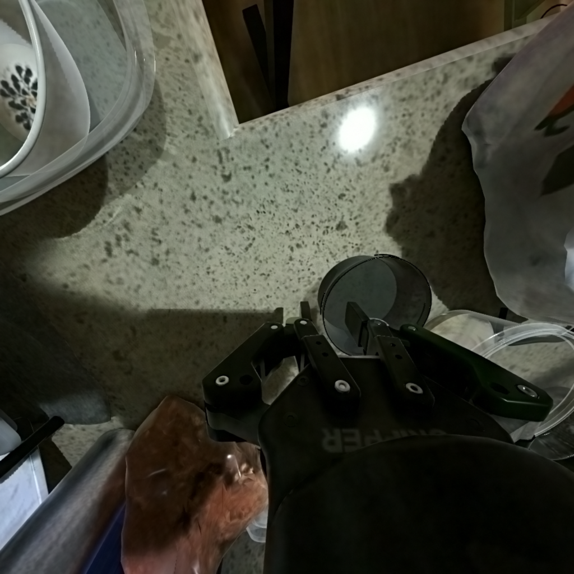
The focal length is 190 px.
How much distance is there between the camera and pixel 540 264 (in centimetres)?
15.3

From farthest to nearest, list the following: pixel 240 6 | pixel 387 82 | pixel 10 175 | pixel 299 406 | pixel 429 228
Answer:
1. pixel 240 6
2. pixel 429 228
3. pixel 387 82
4. pixel 10 175
5. pixel 299 406

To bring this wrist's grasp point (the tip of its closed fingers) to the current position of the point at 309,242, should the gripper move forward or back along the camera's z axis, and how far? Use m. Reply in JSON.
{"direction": "forward", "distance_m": 0.031}

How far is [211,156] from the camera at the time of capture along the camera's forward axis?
6.80 inches

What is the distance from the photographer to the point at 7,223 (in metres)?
0.18

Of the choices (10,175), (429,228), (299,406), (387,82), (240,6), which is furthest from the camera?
(240,6)

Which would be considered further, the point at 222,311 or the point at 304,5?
the point at 304,5

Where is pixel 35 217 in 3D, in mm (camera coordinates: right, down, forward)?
(-244, -68, 181)

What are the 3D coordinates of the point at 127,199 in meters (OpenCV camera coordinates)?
(-0.154, -0.084, 0.180)

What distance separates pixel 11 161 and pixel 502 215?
1.182ft

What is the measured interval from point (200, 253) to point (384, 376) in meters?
0.19

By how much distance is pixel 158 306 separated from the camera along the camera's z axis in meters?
0.21

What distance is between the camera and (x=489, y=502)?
26 mm

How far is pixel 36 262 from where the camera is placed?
7.60 inches

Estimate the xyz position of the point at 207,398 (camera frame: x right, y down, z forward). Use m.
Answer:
(-0.031, 0.044, 0.073)

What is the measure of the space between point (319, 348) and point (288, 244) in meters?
0.13

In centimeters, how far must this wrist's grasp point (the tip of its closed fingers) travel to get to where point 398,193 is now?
14.1

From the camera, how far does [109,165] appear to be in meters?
0.17

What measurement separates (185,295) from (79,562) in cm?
26.2

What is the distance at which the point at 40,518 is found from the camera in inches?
7.07

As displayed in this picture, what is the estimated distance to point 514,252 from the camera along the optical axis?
0.17 metres

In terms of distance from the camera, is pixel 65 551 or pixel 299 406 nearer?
pixel 299 406

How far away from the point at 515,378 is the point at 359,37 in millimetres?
1336

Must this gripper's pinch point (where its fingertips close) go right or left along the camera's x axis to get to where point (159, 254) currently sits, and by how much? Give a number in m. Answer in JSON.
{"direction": "left", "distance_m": 0.170}

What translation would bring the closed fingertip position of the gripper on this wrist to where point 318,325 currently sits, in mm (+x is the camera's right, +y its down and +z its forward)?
(3, 26, 61)

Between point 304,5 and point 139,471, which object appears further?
point 304,5

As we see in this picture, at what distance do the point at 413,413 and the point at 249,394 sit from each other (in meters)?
0.06
